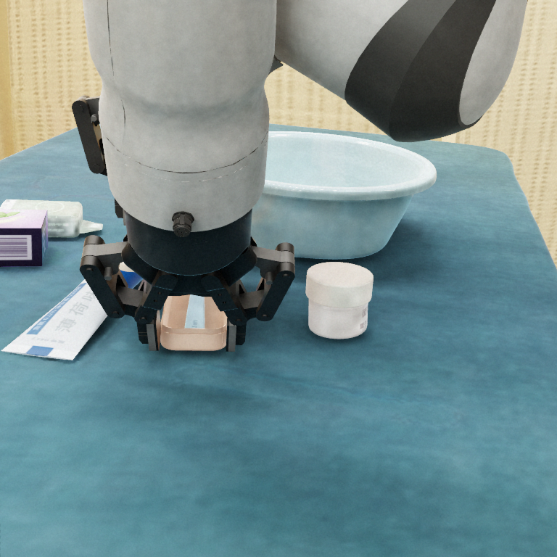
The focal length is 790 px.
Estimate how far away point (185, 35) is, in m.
0.33
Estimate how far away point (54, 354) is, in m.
0.56
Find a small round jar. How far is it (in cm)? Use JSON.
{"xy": [333, 326], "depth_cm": 62.7}
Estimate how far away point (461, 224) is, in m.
0.96
